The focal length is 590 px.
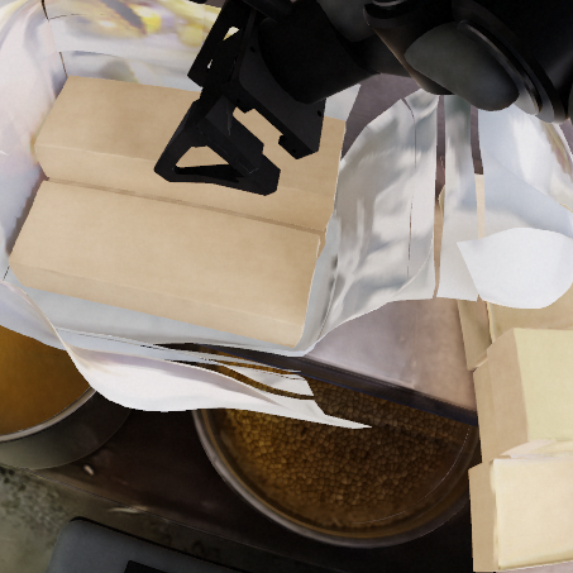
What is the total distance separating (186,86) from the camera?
17.43 inches

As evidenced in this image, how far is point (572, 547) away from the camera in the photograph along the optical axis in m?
0.362

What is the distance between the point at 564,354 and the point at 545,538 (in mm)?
124

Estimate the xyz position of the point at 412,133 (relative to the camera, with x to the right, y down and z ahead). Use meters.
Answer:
(0.094, -0.110, 0.417)

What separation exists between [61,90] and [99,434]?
0.659m

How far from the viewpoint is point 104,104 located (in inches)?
16.58

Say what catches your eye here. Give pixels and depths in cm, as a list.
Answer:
- cream rectangular block (511, 515): 36.6 cm
- tan rectangular block (259, 262): 42.2 cm

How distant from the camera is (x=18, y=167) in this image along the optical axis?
0.406 metres

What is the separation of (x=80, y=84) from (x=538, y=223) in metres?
0.343

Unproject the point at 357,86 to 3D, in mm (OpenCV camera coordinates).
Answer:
(56, -146, 422)

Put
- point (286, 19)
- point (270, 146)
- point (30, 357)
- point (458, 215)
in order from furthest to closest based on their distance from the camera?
point (30, 357) > point (270, 146) > point (458, 215) > point (286, 19)

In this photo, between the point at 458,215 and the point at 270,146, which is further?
the point at 270,146

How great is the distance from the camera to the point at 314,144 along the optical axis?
1.071ft

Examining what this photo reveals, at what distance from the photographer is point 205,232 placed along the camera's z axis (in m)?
0.428

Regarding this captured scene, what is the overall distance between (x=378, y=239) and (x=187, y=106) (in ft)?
0.558

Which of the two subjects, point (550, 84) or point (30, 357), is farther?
point (30, 357)

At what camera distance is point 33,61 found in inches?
15.22

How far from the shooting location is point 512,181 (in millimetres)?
327
